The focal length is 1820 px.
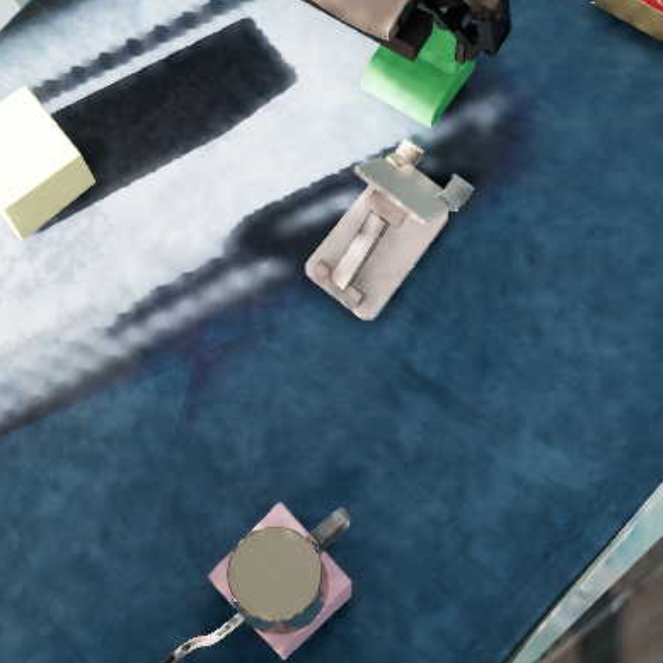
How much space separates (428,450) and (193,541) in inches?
7.41

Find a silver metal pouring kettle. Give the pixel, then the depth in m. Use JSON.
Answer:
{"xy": [278, 580], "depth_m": 1.201}

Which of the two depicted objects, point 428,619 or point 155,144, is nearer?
point 428,619

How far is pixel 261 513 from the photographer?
4.459ft

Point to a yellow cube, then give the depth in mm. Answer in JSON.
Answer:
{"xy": [11, 154], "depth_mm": 1362}

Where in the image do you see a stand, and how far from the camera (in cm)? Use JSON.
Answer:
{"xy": [358, 259], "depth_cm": 136.6}

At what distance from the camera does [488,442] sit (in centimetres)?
136.8

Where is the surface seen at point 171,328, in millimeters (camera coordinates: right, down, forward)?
(-123, -3, 1398)

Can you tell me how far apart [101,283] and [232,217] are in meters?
0.113

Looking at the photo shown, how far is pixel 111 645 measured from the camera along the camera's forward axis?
1337 millimetres

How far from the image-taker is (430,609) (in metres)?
1.337

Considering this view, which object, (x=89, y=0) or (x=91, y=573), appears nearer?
(x=91, y=573)

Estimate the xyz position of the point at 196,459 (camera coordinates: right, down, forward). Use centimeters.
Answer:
(-10.1, 9.6, 137.1)

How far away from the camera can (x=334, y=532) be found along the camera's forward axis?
1260mm

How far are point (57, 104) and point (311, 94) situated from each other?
0.657 ft

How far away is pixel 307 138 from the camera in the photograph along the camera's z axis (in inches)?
56.44

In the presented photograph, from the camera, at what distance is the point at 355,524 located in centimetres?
135.5

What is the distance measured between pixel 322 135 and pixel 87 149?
18.5 centimetres

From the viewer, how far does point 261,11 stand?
57.57 inches
